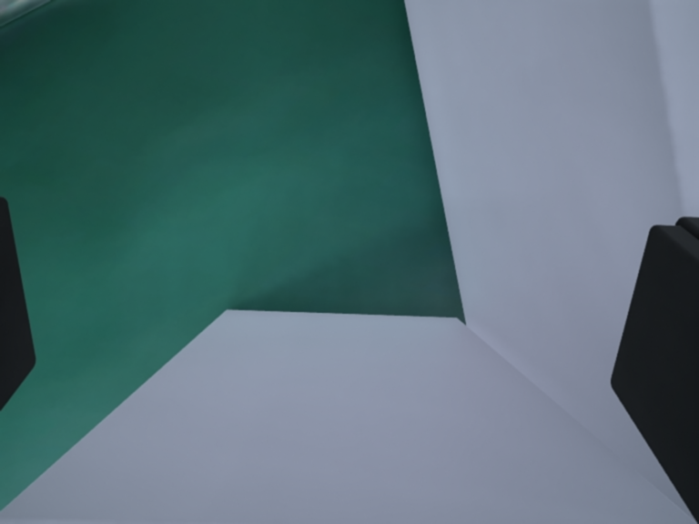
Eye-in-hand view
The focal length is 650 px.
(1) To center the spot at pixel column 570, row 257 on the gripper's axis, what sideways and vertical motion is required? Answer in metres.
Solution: 0.054 to the right and 0.026 down
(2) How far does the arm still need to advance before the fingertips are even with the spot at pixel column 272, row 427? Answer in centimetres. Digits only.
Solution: 4.7
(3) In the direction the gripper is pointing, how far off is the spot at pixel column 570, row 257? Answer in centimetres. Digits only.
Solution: 6.7
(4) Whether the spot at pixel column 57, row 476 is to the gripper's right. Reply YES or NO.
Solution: NO
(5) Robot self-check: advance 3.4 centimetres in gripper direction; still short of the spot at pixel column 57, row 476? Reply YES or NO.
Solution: NO
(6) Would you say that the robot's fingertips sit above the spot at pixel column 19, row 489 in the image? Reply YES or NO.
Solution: YES
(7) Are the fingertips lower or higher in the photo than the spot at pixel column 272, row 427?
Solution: higher
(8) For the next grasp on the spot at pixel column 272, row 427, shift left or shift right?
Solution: left
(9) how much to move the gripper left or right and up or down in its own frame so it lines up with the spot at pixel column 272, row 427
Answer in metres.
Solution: 0.014 to the left and 0.057 down
